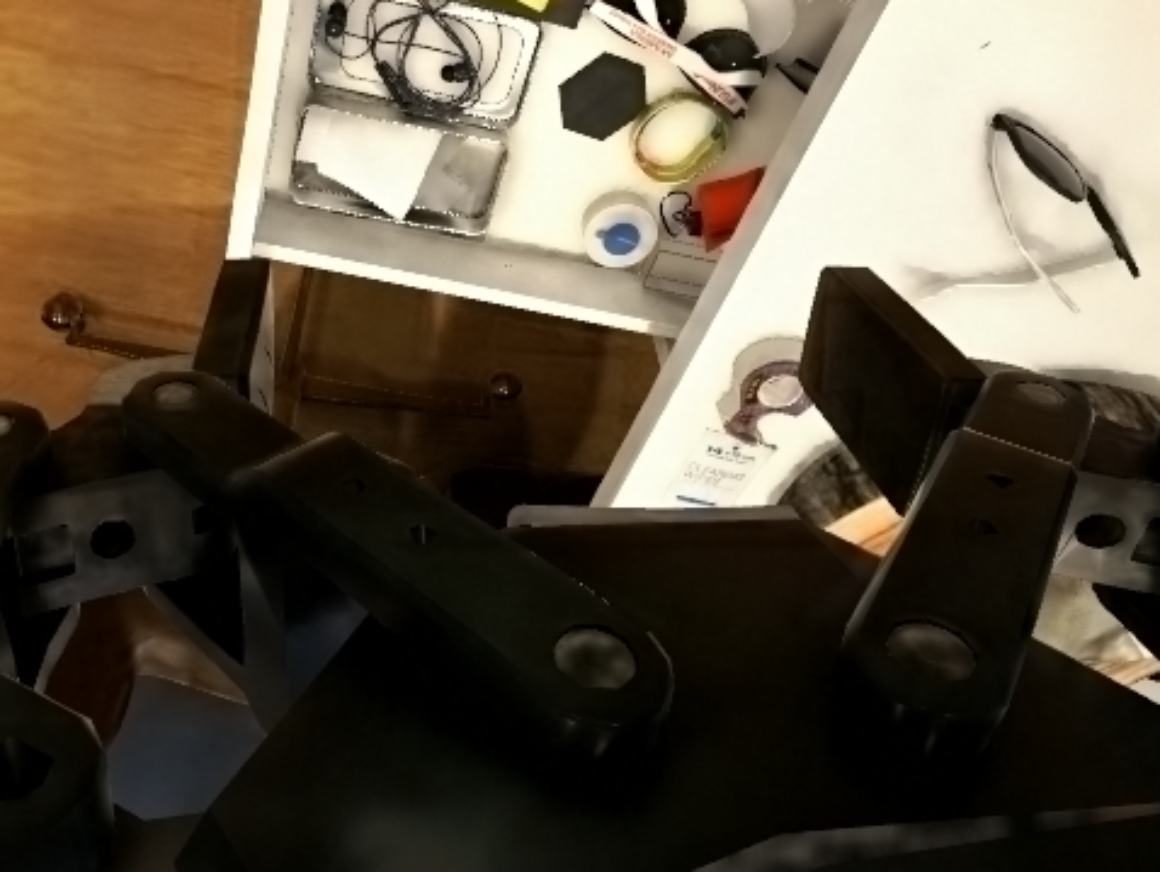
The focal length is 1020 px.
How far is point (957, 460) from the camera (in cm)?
9.8
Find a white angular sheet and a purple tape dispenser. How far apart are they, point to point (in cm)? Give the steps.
White angular sheet: pixel (367, 154), depth ~ 73.9 cm
Purple tape dispenser: pixel (787, 392), depth ~ 68.9 cm
Offset across the image ~ 33.3 cm
Depth offset = 73.9 - 68.9 = 5.0 cm
Straight-line distance = sqrt(offset across the image**2 + depth offset**2) = sqrt(33.3**2 + 5.0**2) = 33.7 cm
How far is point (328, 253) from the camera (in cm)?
74.7
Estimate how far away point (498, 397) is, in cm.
166.0
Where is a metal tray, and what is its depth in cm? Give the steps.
Position in the image: (505, 78)
Opposite edges: (313, 31), (530, 77)
Span in the image = sqrt((530 - 313)**2 + (77 - 31)**2) = 222 px
Physical span ~ 15.4 cm
Depth = focal length * physical span / span in the image = 1020 * 15.4 / 222 = 70.8 cm
